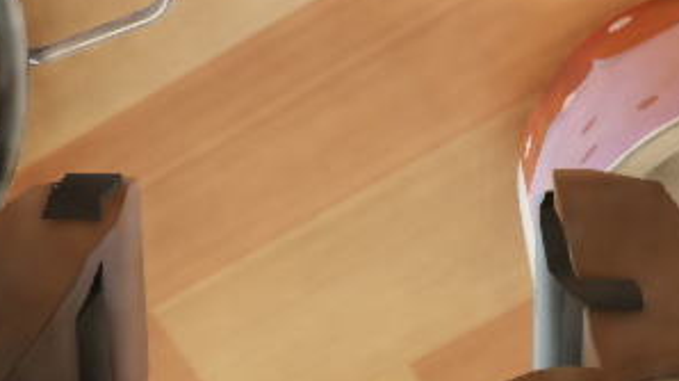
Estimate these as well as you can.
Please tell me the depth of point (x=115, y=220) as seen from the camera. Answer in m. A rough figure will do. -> 0.15 meters.
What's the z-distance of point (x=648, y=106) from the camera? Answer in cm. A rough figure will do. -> 21 centimeters.
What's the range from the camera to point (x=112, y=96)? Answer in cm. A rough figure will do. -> 26 centimeters.
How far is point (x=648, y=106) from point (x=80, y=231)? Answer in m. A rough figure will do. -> 0.09 meters.
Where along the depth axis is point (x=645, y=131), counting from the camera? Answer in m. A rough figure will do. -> 0.20 meters.
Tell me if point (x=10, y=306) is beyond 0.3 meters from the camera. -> No.
